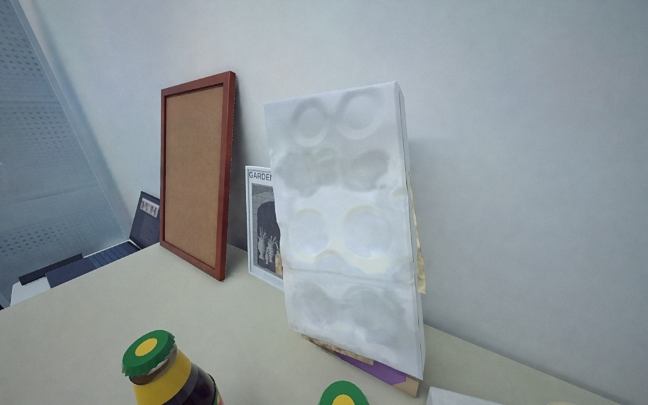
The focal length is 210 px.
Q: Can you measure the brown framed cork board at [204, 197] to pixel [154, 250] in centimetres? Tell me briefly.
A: Roughly 27.2cm.
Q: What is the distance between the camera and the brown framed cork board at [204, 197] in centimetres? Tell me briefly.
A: Approximately 47.2cm.
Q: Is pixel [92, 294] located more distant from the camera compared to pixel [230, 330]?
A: yes
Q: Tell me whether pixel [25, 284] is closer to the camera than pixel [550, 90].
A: no
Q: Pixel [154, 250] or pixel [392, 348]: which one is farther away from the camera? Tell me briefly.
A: pixel [154, 250]
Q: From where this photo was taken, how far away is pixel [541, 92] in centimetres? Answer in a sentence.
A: It's 20.0cm away.
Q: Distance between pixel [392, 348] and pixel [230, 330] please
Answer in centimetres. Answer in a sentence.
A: My estimate is 26.4cm.
